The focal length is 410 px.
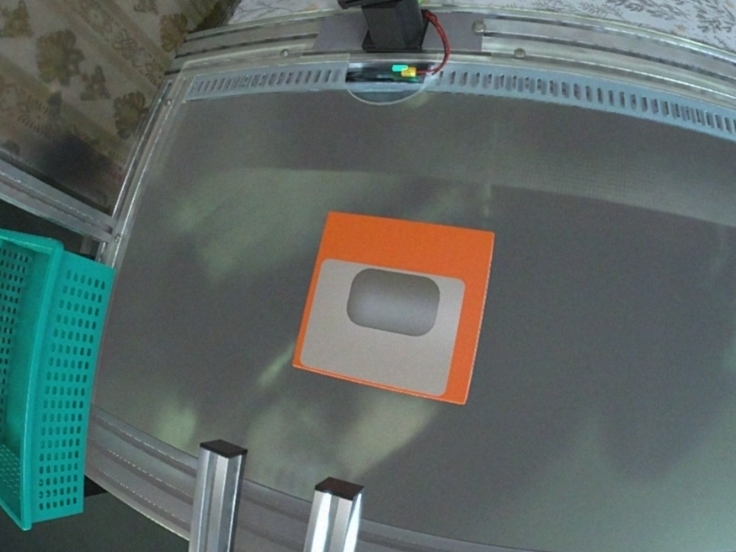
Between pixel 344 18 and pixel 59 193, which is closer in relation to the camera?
pixel 59 193

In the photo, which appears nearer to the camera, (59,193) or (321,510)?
(321,510)

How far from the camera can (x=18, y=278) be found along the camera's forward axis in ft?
1.45

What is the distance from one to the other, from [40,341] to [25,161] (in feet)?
0.60

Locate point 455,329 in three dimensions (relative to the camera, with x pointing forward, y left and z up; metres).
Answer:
(0.243, -0.052, -0.032)

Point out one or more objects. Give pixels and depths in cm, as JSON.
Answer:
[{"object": "orange carton", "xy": [399, 310], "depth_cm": 25.4}, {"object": "teal basket", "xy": [49, 299], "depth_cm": 31.4}]

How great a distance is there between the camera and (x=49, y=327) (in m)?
0.32

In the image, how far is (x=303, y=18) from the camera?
1.412 ft

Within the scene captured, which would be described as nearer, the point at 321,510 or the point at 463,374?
the point at 463,374

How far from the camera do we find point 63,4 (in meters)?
0.29

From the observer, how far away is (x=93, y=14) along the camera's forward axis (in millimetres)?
336

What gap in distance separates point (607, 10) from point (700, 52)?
117mm

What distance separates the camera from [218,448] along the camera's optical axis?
0.30m

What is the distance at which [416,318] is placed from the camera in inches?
9.85

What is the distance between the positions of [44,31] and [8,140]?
12.2 centimetres

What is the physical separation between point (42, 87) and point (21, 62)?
4.0cm

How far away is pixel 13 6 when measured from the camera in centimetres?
23.9

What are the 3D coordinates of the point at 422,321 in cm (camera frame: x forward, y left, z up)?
(24.9, -3.3, -2.8)
